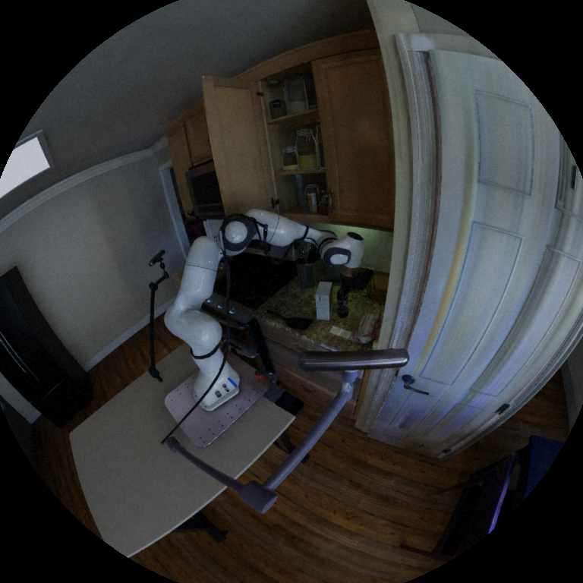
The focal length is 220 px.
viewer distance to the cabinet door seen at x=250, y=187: 99.2cm.
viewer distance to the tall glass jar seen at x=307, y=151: 92.9cm.
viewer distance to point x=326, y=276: 154.1cm.
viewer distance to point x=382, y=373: 90.2cm.
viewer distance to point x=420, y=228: 51.0cm.
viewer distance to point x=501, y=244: 35.5cm.
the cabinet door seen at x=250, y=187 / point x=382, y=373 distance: 112.0cm.
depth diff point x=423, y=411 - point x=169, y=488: 38.4cm.
